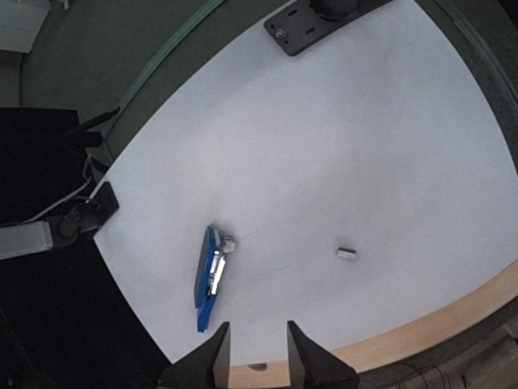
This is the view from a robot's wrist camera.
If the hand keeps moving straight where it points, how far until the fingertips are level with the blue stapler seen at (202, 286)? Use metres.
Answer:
Still 0.159 m.
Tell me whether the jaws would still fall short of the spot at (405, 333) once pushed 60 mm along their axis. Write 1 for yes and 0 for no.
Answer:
1
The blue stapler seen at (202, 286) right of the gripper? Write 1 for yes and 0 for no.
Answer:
0
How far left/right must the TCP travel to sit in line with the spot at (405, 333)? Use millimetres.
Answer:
242 mm to the right or so.
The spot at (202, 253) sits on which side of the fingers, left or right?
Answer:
Left, that's it.
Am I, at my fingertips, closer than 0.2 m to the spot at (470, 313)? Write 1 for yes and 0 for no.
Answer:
0
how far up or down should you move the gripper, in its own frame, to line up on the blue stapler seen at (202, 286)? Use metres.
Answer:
Move the gripper 0.011 m down.
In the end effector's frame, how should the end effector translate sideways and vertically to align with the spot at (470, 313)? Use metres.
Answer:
Go 0.351 m to the right and 0.081 m down.
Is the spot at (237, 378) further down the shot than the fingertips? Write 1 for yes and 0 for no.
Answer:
1.
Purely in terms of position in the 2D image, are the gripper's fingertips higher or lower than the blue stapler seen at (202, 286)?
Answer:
In the 2D image, the gripper's fingertips appear lower than the blue stapler seen at (202, 286).
